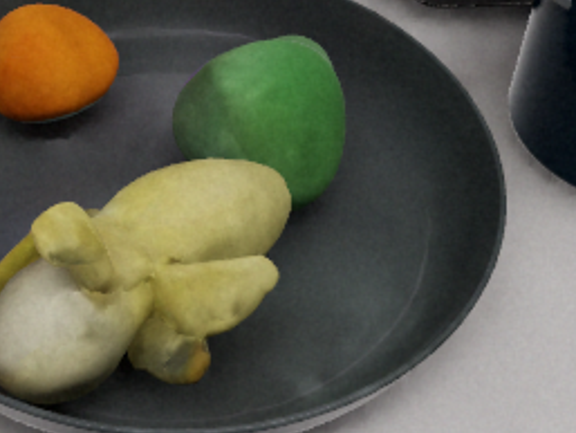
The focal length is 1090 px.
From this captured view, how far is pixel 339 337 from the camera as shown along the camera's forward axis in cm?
40.0

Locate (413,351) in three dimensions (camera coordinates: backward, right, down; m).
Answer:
(-0.385, 0.043, 0.047)

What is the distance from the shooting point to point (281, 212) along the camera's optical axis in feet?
1.251

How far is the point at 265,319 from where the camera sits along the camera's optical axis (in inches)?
15.82

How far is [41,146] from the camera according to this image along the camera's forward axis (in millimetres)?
451

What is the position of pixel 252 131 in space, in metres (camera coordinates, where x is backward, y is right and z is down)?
(-0.401, -0.013, -0.031)

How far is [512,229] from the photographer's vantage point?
17.97 inches

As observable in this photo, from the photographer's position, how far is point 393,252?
43.2 centimetres

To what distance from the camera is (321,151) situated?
412 mm

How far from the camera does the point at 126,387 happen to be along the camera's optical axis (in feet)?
1.227

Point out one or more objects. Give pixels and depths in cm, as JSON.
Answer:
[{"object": "pale yellow toy food", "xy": [166, 234], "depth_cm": 35.3}]
